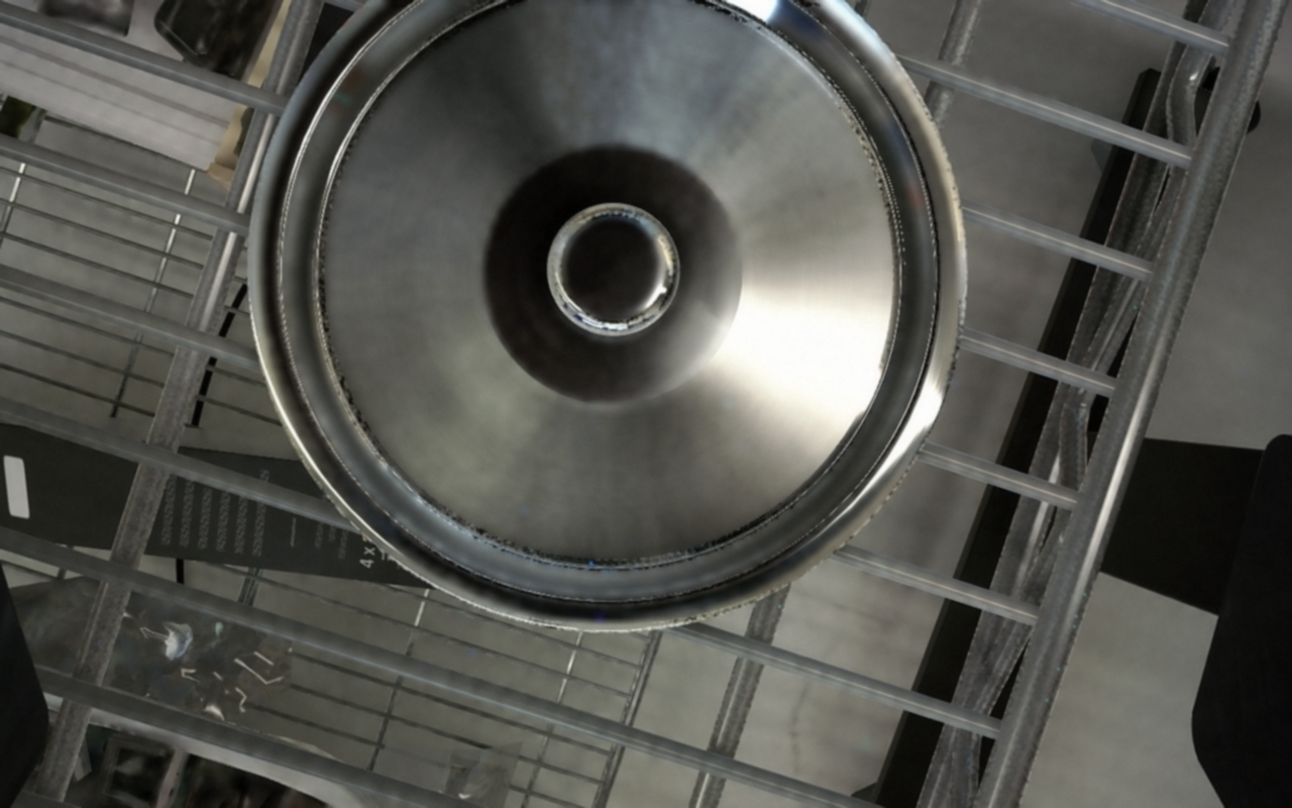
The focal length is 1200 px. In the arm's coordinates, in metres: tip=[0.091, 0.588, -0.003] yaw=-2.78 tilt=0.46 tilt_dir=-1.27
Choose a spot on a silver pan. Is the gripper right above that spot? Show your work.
Silver pan: at (536, 270)
Going straight down, the gripper lands at: (612, 438)
Gap right in the picture: about -0.010 m
Gap up in the picture: about 0.023 m
Picture right, in the arm's axes = (cos(yaw), sin(yaw)) = (cos(-2.78), sin(-2.78)) = (-0.935, -0.354)
Picture up, in the arm's axes = (-sin(yaw), cos(yaw)) = (0.354, -0.935)
Move = gap right * picture right + gap up * picture up = -0.010 * (-0.935, -0.354) + 0.023 * (0.354, -0.935) = (0.017, -0.018) m
Target = tip + move = (0.091, 0.588) + (0.017, -0.018) = (0.108, 0.570) m
Distance to move = sqrt(0.017^2 + (-0.018)^2) = 0.025 m
Lined up (within 0.02 m)? 0.025 >= 0.02, so no
